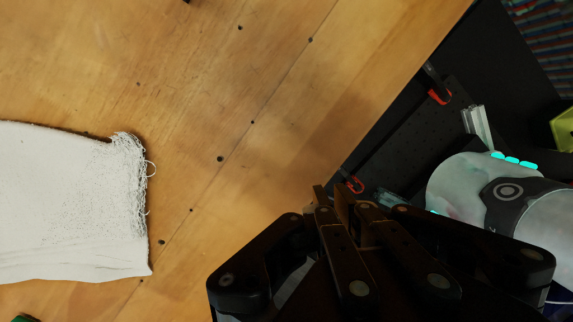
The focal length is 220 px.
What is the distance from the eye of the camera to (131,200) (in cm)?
28.3

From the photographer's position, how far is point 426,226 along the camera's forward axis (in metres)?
0.106

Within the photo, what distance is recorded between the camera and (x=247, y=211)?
1.073 ft

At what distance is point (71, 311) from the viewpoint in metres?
0.339

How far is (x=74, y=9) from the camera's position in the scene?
9.45 inches

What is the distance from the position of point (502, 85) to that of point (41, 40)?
73.7 centimetres

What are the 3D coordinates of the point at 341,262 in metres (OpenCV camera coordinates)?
(0.020, 0.036, 0.077)

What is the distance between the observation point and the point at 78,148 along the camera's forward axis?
261 millimetres

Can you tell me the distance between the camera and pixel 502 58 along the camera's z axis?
418 millimetres

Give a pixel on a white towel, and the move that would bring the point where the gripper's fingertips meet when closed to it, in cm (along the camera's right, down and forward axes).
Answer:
(69,194), offset (-31.6, 1.6, 11.2)

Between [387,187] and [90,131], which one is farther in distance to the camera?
[387,187]

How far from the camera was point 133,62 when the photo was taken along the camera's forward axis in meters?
0.259

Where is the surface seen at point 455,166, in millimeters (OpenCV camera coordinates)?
(299, 10, 380)

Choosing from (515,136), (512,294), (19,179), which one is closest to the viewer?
(512,294)

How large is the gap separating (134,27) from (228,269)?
0.989 feet

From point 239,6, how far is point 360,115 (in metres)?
0.206

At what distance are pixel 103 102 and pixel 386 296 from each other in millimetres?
346

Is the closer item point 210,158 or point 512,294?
point 512,294
